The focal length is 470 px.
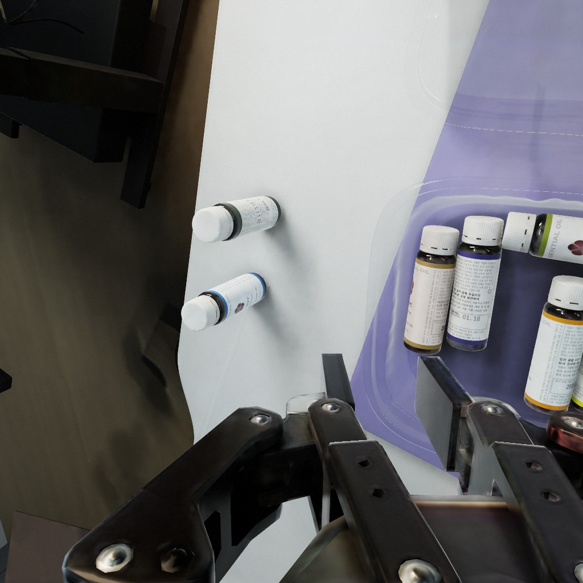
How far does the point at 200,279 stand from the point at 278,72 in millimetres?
169

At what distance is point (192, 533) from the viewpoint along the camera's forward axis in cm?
8.0

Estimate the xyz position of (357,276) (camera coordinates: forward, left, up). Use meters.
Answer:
(0.331, -0.046, 0.010)

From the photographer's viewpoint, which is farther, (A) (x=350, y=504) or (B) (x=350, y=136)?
(B) (x=350, y=136)

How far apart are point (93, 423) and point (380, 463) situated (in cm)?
183.5

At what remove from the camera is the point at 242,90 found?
1.089ft

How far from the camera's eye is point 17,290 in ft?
5.579

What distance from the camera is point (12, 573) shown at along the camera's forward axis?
1217 mm

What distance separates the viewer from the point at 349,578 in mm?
75

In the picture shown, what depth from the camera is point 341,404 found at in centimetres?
12.4

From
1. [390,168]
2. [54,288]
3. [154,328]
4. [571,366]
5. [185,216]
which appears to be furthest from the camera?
[54,288]

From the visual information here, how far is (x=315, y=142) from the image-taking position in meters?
0.319

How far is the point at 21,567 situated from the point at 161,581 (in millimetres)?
1477

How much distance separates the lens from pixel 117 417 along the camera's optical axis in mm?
1645

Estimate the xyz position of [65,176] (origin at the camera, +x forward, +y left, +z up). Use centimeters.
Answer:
(145.5, 69.8, 35.4)

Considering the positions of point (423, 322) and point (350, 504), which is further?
point (423, 322)

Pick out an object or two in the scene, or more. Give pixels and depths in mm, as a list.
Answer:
- white bottle (466,302): 275 mm

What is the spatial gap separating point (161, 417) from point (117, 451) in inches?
11.57
